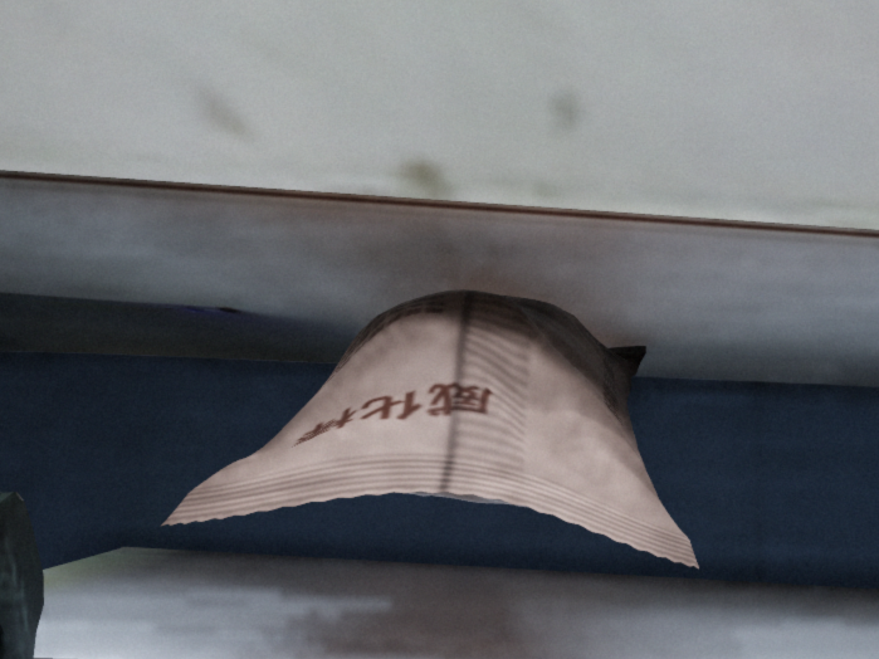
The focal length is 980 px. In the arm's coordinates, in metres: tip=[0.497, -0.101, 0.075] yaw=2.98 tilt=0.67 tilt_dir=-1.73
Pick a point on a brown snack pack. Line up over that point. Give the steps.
Brown snack pack: pixel (463, 367)
Where the gripper would land: (493, 493)
Offset right in the picture ≈ -0.004 m
Offset up in the picture ≈ 0.022 m
Picture right, in the arm's axes = (cos(yaw), sin(yaw)) = (cos(2.98), sin(2.98)) = (-0.987, 0.161)
Picture up, in the arm's axes = (-sin(yaw), cos(yaw)) = (-0.161, -0.987)
Move = offset right · picture right + offset up · picture up = -0.004 · (-0.987, 0.161) + 0.022 · (-0.161, -0.987) = (0.000, -0.022) m
Target = tip + move = (0.497, -0.101) + (0.000, -0.022) = (0.497, -0.123) m
Distance to move = √(0.000² + (-0.022)²) = 0.022 m
Already lined up (within 0.02 m)? 0.022 ≥ 0.02, so no
